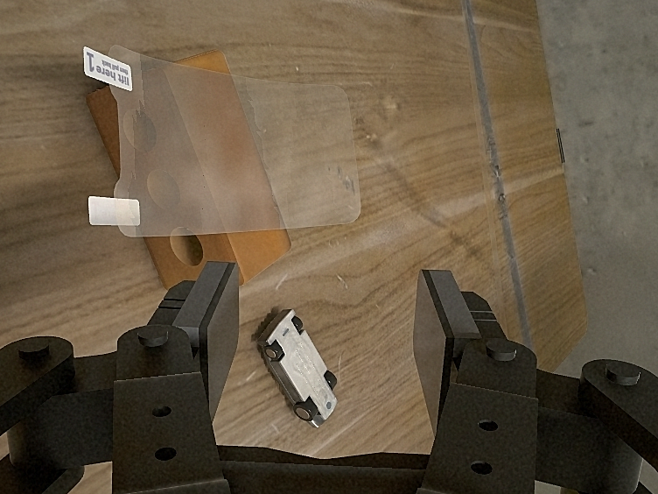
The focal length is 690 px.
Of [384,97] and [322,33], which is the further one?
[384,97]

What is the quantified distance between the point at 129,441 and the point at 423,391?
79mm

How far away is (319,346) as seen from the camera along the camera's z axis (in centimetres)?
43.2

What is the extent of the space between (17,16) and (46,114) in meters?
0.042

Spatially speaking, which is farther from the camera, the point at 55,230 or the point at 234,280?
the point at 55,230

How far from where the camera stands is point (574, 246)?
0.877 m

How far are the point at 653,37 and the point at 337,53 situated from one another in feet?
1.627

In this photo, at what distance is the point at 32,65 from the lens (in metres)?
0.289

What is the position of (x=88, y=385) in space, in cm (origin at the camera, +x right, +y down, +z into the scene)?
(-3.9, 2.3, 11.2)

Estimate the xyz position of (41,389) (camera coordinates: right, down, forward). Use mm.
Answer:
(-44, 22, 105)

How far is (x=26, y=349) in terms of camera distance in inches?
4.30

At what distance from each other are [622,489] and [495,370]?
0.028 metres

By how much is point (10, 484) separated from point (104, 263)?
208 millimetres

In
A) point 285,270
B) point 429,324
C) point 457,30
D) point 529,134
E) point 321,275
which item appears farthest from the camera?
point 529,134

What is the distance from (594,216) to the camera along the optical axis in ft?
2.870

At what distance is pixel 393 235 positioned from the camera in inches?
20.38

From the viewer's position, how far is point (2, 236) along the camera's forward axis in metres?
0.272

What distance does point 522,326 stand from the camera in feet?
2.327

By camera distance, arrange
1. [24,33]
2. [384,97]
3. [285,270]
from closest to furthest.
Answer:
[24,33], [285,270], [384,97]

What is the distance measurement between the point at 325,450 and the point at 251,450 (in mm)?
347

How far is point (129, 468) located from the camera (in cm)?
7.8

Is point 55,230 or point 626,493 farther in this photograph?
point 55,230

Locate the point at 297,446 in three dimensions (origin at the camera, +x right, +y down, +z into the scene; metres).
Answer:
(-0.018, 0.117, 0.405)
